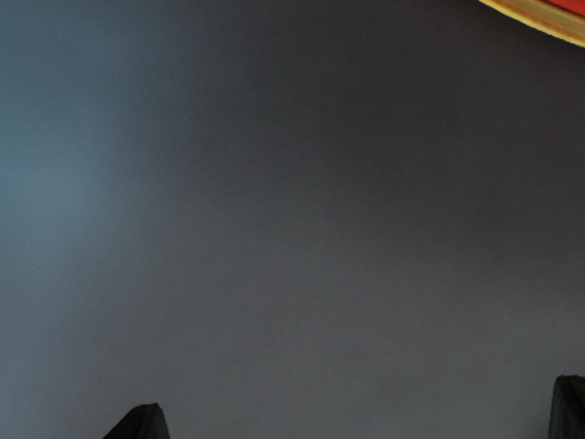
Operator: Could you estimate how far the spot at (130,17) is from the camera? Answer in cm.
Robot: Estimated at 14.8 cm.
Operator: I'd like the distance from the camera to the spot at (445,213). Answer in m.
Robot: 0.162 m.
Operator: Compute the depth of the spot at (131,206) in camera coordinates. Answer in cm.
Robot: 16.3 cm, roughly.
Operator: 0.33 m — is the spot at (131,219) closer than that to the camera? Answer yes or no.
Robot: yes
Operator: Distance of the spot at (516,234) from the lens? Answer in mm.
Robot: Depth: 163 mm.
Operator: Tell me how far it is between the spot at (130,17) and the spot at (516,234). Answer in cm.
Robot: Approximately 9.0 cm.
